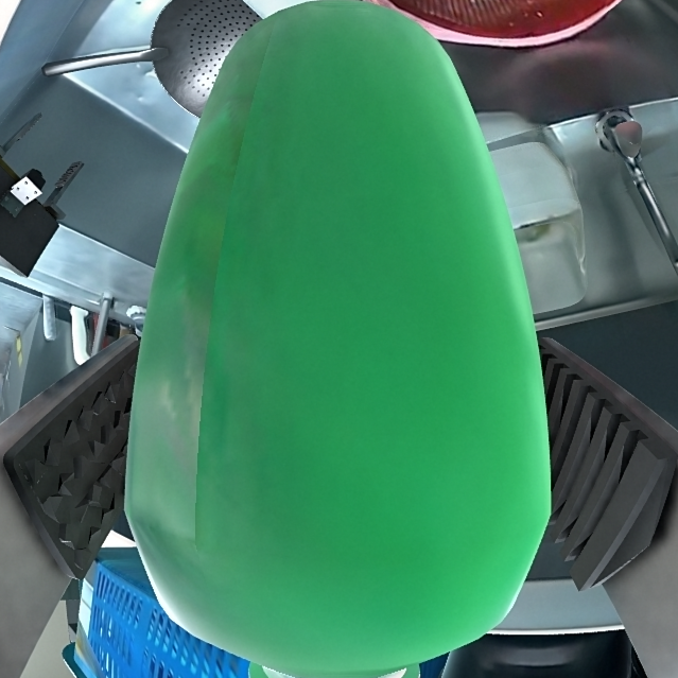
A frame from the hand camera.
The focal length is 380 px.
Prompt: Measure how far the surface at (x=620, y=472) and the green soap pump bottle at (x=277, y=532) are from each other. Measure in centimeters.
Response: About 4.1cm, straight-line.

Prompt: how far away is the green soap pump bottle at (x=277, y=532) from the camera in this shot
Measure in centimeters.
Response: Roughly 2.9cm from the viewpoint.

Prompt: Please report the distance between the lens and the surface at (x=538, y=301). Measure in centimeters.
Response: I'd estimate 44.6cm.

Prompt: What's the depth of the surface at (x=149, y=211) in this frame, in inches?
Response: 25.0in from the camera.

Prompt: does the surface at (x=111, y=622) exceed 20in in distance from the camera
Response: no

